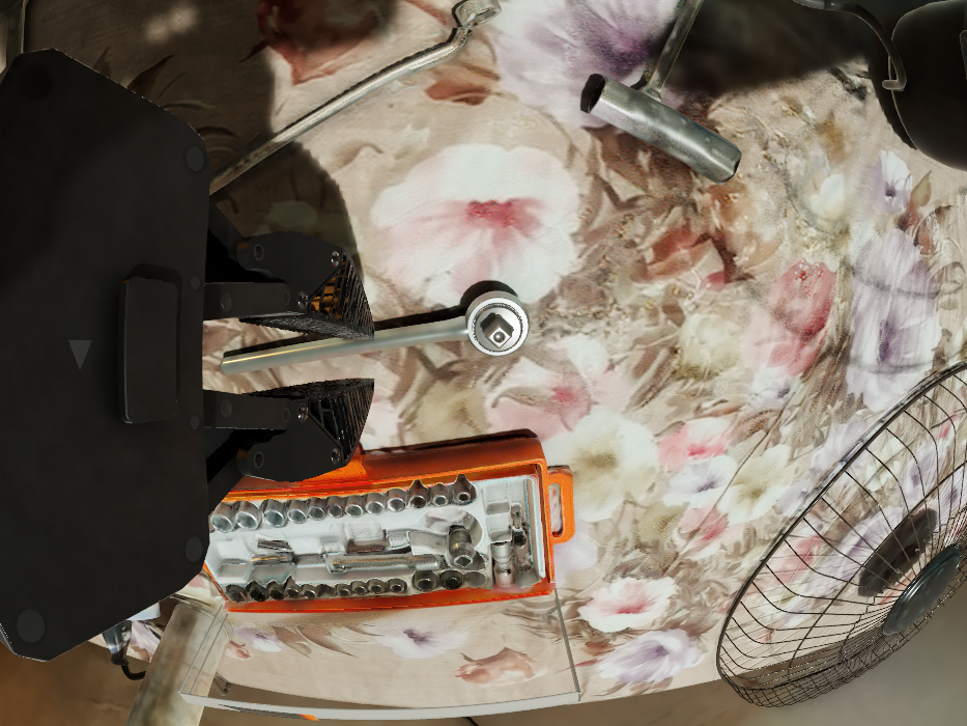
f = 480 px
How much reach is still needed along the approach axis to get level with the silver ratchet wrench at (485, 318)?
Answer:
About 32 mm, forward only.
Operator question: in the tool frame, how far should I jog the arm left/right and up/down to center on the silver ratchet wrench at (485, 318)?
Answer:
It's 47 mm right and 19 mm up.
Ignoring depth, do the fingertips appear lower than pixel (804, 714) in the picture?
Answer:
No.
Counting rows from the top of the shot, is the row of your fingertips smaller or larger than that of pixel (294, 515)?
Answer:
The row number is smaller for the fingertips.
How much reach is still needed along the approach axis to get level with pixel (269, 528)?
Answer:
About 41 mm, forward only.
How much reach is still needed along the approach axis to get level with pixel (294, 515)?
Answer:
About 43 mm, forward only.
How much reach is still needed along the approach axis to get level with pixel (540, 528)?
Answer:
About 80 mm, forward only.
